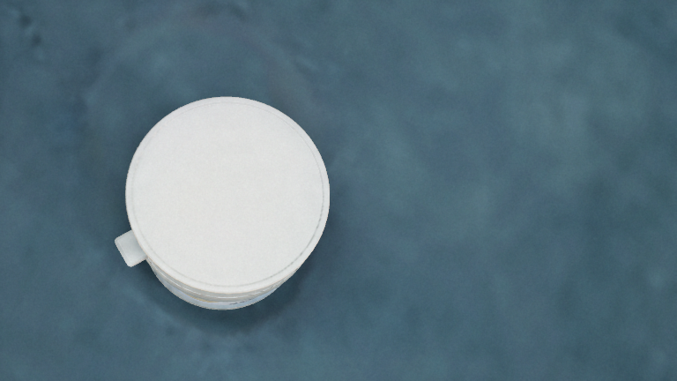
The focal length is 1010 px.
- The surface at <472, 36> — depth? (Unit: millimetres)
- 340 mm
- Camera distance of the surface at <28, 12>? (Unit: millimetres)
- 320 mm
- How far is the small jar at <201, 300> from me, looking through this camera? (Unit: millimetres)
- 294 mm
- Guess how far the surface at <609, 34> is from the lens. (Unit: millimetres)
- 348 mm
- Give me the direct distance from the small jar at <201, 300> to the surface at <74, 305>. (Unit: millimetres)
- 38 mm
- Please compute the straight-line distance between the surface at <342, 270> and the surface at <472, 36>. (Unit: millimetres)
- 92 mm
